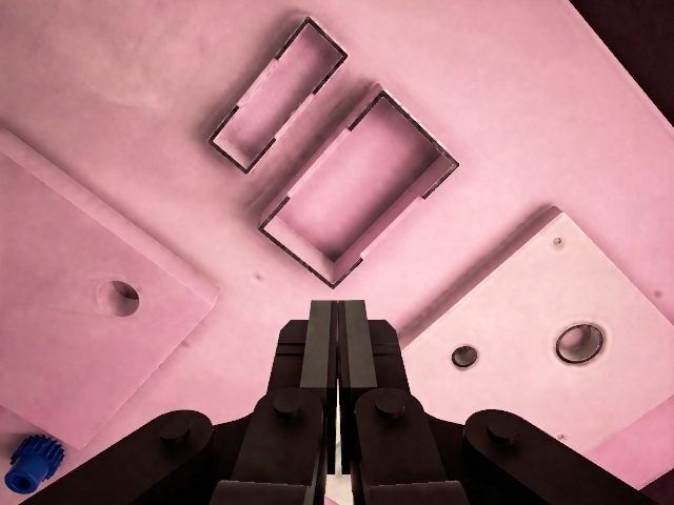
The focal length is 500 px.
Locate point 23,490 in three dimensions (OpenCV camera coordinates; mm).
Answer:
(-146, 111, 235)

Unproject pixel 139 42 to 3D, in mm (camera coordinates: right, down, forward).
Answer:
(-69, -73, 176)

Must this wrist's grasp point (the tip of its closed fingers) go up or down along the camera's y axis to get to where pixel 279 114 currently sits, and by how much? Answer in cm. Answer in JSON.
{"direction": "up", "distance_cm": 7.4}

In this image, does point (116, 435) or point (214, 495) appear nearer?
point (214, 495)

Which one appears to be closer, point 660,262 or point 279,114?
point 279,114

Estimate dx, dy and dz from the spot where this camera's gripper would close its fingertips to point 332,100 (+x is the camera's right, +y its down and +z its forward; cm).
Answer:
(-0.2, -7.9, 5.8)

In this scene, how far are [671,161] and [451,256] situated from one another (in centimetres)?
9.0

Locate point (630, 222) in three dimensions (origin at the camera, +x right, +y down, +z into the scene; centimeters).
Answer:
(11.8, -1.2, 20.4)

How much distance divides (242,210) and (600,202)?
142mm

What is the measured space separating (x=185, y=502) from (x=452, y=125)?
0.154 metres

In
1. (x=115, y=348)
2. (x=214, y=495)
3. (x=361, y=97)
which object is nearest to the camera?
(x=214, y=495)

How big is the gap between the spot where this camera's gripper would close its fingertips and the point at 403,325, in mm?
101

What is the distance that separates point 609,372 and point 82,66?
0.246 meters

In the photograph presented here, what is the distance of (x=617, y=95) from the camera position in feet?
0.603

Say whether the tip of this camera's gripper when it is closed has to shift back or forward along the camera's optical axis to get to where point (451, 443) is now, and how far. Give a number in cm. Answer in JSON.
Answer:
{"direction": "back", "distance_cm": 3.9}

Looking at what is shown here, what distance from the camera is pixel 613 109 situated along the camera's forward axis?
0.610 feet

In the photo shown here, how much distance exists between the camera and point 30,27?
17.5 cm

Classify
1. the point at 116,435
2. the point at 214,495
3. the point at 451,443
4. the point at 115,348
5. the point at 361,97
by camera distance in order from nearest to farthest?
the point at 214,495 < the point at 451,443 < the point at 361,97 < the point at 115,348 < the point at 116,435

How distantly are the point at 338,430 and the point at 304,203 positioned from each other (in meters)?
0.110

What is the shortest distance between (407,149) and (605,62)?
0.075 metres

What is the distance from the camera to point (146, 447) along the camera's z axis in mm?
80

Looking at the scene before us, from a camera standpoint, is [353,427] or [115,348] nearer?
[353,427]

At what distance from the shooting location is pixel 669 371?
223 millimetres

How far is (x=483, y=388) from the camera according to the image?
227 mm

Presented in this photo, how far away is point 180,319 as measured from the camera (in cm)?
20.5

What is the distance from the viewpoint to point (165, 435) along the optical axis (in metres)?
0.080

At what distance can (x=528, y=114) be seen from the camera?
0.612 feet
